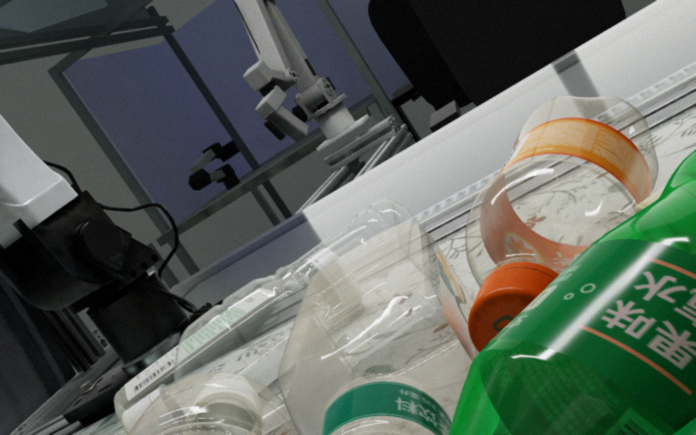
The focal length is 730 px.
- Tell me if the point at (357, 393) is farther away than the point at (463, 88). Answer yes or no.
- no
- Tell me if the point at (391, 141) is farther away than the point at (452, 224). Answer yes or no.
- yes
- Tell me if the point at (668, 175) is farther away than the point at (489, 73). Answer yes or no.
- no
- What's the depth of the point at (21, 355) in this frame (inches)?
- 34.7 inches
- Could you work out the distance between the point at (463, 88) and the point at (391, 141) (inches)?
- 30.8 inches
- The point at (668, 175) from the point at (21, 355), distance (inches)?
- 31.1 inches
